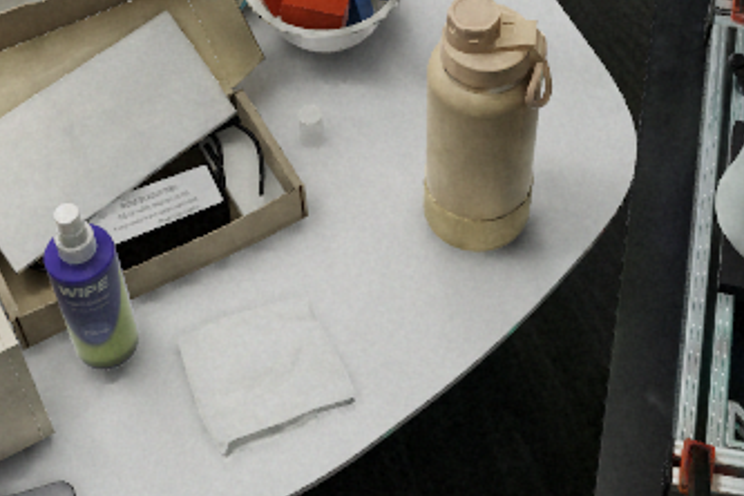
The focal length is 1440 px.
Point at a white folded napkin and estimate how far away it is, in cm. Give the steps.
Pixel: (264, 378)
Edge pixels: (196, 401), (327, 340)
Apparent span = sqrt((327 - 196)^2 + (401 - 340)^2) = 145 px
True span: about 11.5 cm
Depth = focal length * true span / apparent span = 1440 * 11.5 / 145 = 114.2 cm
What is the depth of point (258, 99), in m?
1.346
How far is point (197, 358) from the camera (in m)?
1.161
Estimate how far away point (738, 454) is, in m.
1.085
